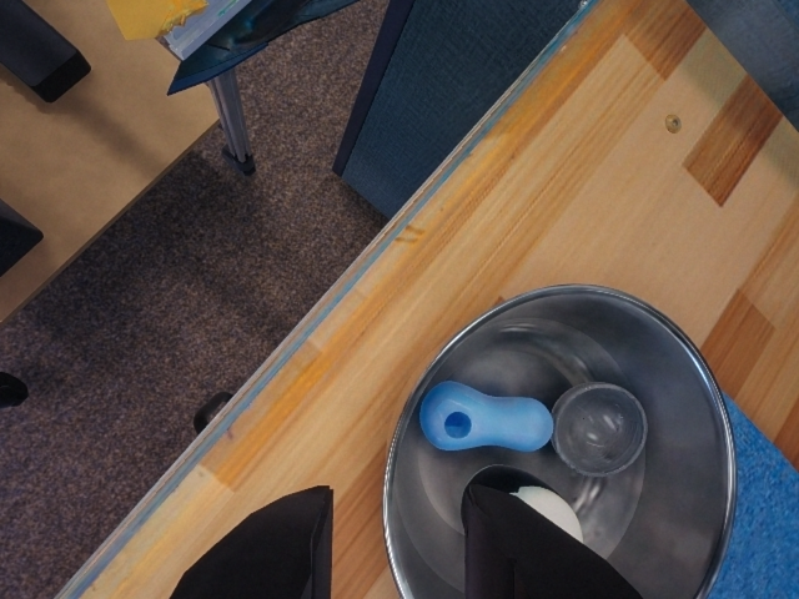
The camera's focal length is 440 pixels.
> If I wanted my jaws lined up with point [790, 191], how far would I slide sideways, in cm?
right by 19.2 cm
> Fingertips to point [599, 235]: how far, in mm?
approximately 150 mm
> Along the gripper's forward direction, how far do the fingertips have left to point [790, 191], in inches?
approximately 4.4 in
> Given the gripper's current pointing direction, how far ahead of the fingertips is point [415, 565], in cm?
approximately 4.3 cm
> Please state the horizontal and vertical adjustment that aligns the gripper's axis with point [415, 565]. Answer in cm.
right by 0.4 cm, down by 2.5 cm
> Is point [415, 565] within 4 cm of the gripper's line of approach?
yes
